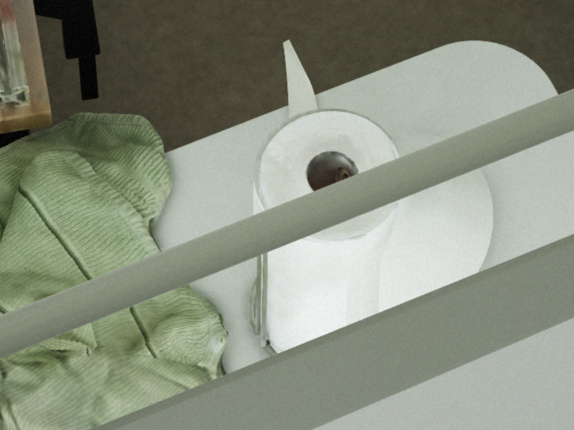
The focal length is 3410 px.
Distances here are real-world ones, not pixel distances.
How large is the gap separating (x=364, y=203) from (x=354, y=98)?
183.7 cm

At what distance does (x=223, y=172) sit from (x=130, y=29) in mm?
944

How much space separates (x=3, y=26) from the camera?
3.158 metres

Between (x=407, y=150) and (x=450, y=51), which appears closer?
(x=407, y=150)

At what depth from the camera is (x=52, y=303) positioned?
131.4 centimetres

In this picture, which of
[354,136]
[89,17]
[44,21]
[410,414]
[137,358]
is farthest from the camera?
[44,21]

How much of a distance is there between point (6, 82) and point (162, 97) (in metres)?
0.878

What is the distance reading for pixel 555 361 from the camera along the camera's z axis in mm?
1341

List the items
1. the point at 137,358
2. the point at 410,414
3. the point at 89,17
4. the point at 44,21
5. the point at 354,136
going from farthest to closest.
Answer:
the point at 44,21 > the point at 89,17 > the point at 137,358 > the point at 354,136 > the point at 410,414

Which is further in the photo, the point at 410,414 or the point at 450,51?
the point at 450,51

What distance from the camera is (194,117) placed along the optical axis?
4.003m

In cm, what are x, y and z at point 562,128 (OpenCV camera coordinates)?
(11.0, -3.5, 135.5)

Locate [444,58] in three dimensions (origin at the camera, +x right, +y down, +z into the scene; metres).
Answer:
(0.148, -0.147, 3.192)

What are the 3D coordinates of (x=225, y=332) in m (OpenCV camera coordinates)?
(-0.054, 0.105, 3.030)

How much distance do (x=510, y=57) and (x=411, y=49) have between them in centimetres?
85.7

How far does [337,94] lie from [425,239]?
0.282 m

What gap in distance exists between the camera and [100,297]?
131.6 centimetres

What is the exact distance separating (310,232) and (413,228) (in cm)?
156.6

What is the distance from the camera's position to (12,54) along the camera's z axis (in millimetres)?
3144

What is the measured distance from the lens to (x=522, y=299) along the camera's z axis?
135.3cm

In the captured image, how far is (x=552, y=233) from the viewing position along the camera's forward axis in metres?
3.112

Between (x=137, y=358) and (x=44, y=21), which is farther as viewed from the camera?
(x=44, y=21)

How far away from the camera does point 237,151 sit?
3146mm
